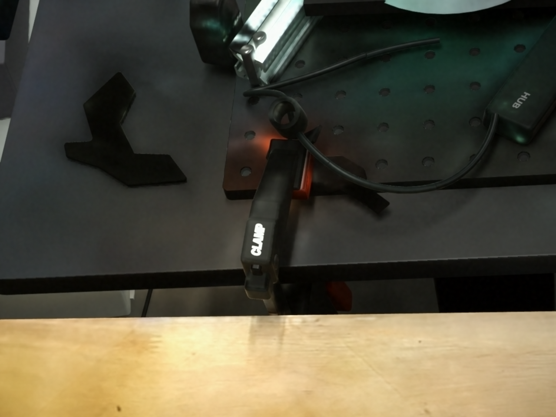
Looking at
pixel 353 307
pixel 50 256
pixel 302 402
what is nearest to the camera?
pixel 302 402

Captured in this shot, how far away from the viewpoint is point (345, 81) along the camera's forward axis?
72.5cm

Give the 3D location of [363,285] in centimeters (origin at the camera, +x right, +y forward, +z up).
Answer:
(10.4, 152.8, -9.3)

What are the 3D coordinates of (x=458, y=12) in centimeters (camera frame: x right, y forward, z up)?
(10.0, 69.6, 10.8)

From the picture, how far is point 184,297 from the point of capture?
1.565 m

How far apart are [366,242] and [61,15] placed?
0.911 ft

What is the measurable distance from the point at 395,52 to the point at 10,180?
0.239 meters

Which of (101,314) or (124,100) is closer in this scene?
(124,100)

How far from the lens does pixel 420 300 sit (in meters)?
1.501

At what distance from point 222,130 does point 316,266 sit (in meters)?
0.114

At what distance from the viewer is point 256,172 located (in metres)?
0.700

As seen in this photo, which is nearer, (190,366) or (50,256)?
(190,366)

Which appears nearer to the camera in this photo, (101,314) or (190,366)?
(190,366)

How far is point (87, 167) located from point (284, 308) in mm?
150

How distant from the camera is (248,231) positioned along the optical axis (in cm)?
63.6

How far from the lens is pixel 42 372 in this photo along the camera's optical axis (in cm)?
67.2

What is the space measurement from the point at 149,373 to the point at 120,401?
20 millimetres

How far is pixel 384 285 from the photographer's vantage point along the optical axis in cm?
152.2

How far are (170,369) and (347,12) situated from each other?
22.7 cm

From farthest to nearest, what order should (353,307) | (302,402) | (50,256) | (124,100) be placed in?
1. (353,307)
2. (124,100)
3. (50,256)
4. (302,402)

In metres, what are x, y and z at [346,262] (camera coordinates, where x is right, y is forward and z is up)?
(0.036, 0.666, -0.028)

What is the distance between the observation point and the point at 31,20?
4.665ft

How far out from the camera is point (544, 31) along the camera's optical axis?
0.699 meters
